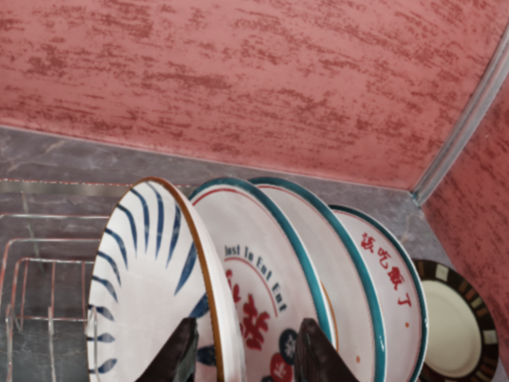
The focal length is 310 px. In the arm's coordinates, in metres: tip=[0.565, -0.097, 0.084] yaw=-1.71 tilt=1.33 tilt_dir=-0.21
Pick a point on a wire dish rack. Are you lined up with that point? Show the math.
Wire dish rack: at (80, 187)
Where the gripper would land if it went straight down: (235, 347)
Error right in the image: about -0.118 m
Error up in the image: about 0.128 m
Image right, in the arm's axes = (cos(yaw), sin(yaw)) = (cos(-1.71), sin(-1.71)) = (-0.139, -0.990)
Image up, in the arm's axes = (-sin(yaw), cos(yaw)) = (0.990, -0.139)
Move = error right * image right + error up * image up = -0.118 * (-0.139, -0.990) + 0.128 * (0.990, -0.139) = (0.143, 0.099) m
Goal = tip + move = (0.565, -0.097) + (0.143, 0.099) = (0.708, 0.002) m
Length of the move = sqrt(0.143^2 + 0.099^2) = 0.174 m
Lined up (within 0.02 m)? 0.174 >= 0.02, so no
